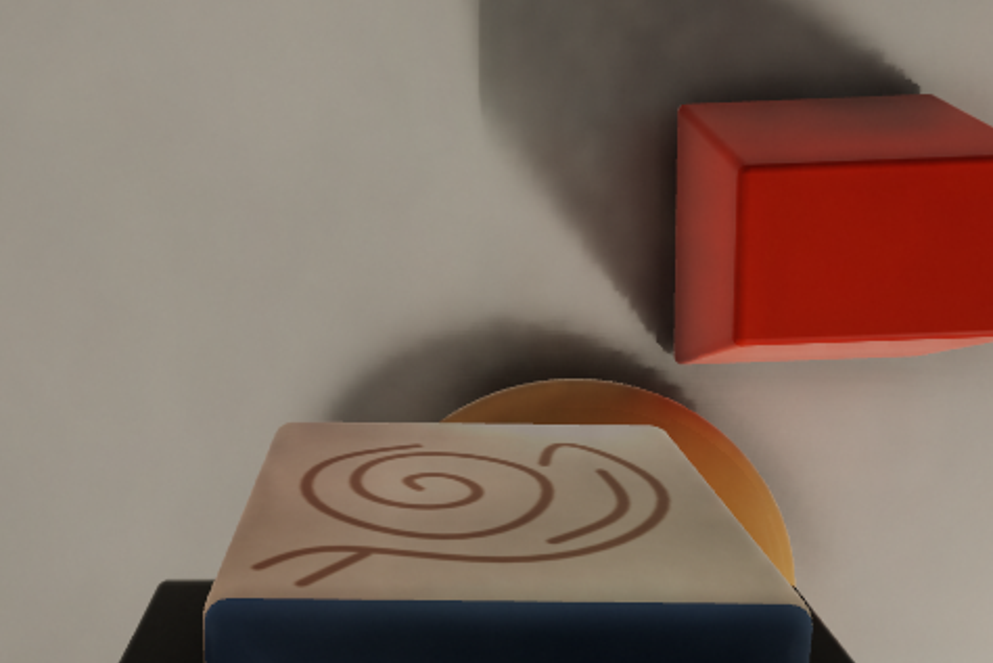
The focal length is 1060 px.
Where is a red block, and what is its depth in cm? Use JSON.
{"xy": [847, 197], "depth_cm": 13.5}
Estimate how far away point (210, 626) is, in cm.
5.0
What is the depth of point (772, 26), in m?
0.163
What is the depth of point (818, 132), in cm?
14.6
